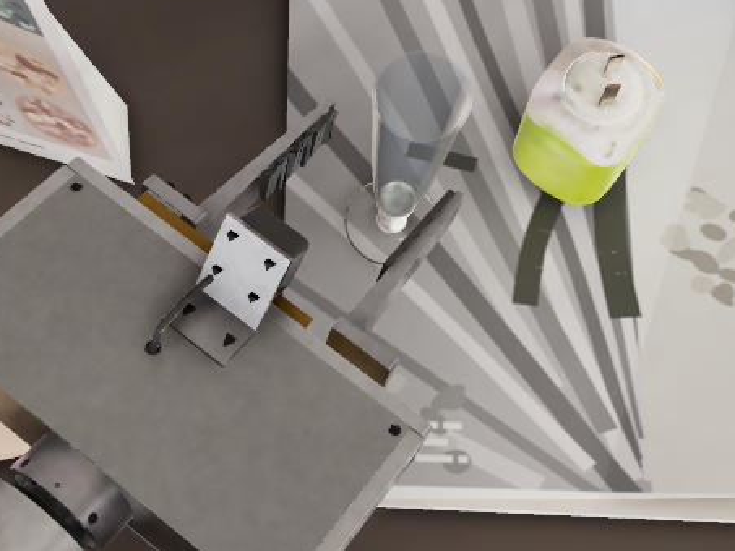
**What is the distance between the camera and the plug adapter at pixel 576,128? (Unit: inches) Digits only.**
18

**What is the distance between the camera and the surface at 208,350? (Unit: inches) Digits only.**
14

**What is the distance between the camera and the clear tall footed glass at pixel 403,167? (Unit: inches) Digits only.**
17

**What is the distance between the camera and the surface at 177,524? (Unit: inches) Digits only.**
13

**What is the distance between the camera and the surface at 459,465? (Unit: inches) Digits only.**
20

